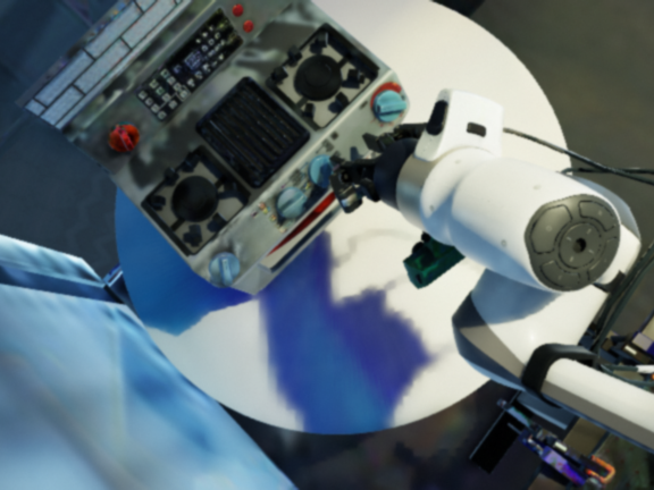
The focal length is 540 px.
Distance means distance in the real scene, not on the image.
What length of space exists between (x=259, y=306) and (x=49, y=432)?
0.535 metres

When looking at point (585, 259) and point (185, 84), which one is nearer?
point (585, 259)

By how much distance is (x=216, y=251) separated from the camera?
27.39 inches

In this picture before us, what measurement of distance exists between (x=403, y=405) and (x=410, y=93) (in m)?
0.600

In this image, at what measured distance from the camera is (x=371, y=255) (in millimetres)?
1035

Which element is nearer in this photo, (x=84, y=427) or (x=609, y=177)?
(x=84, y=427)

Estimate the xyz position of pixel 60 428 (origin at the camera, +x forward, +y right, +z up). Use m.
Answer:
(1.152, -0.584, -0.402)

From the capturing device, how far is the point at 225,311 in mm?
1051

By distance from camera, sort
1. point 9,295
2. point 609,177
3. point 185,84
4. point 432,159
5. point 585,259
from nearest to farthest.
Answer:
1. point 585,259
2. point 432,159
3. point 185,84
4. point 9,295
5. point 609,177

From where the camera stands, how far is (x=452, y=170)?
17.62 inches

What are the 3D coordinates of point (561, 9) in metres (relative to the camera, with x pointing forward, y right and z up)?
(2.242, 0.949, 0.956)

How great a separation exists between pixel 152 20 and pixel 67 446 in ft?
2.992

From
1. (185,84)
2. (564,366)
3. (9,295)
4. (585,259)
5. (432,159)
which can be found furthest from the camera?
(9,295)

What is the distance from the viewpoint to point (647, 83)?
2.143 metres

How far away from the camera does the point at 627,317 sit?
78.40 inches

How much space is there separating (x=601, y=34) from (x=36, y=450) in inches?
93.62

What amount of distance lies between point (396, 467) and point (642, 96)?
168.6cm

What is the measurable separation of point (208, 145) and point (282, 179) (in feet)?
0.375

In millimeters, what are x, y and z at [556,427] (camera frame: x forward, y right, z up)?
(1949, 809, -643)

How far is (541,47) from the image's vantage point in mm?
2223

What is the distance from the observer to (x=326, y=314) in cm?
102.6

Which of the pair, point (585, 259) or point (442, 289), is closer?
point (585, 259)

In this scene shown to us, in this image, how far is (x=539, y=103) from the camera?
1.046 m
